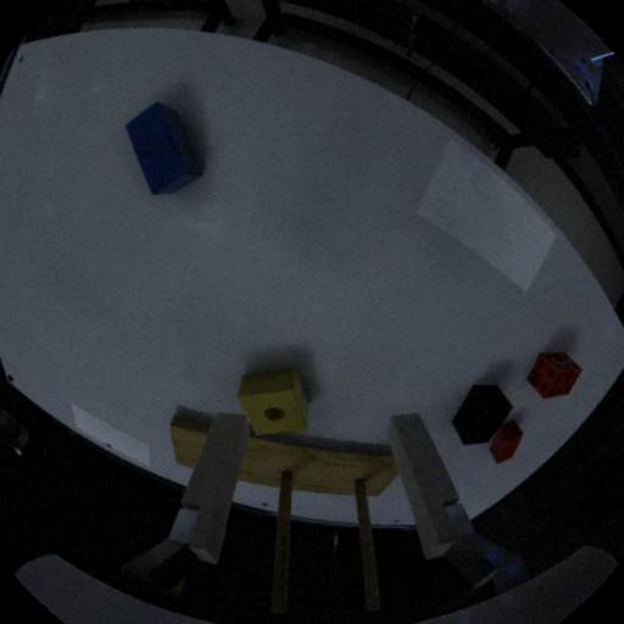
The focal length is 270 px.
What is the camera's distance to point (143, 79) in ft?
0.423

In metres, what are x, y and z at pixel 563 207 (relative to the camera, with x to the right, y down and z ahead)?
(1.462, -0.605, 1.031)

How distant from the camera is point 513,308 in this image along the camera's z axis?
0.705ft

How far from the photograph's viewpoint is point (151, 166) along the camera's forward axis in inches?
5.43

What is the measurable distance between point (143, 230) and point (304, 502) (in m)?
0.420

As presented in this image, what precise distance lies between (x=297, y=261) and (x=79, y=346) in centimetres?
26.9

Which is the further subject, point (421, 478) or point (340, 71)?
point (340, 71)

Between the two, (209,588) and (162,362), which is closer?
(162,362)

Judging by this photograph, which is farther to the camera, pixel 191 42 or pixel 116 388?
pixel 116 388

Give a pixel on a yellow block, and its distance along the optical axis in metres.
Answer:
(277, 396), 0.214 metres

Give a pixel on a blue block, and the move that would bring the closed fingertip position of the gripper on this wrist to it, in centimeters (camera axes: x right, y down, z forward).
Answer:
[165, 146], offset (-9.6, -16.7, -0.9)

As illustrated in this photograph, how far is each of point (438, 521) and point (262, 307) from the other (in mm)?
183

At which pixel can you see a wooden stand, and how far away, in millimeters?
(265, 463), 275 millimeters

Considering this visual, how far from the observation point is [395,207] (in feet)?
0.591

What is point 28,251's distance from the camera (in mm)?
182

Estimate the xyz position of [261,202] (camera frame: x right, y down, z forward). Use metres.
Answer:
(-0.035, -0.076, 0.179)

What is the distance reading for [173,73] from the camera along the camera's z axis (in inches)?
5.14

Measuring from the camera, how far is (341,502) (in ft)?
1.175

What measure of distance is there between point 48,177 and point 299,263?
267mm

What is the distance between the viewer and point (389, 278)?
20.3 centimetres

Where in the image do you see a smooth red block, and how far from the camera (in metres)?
(501, 444), 0.278 metres
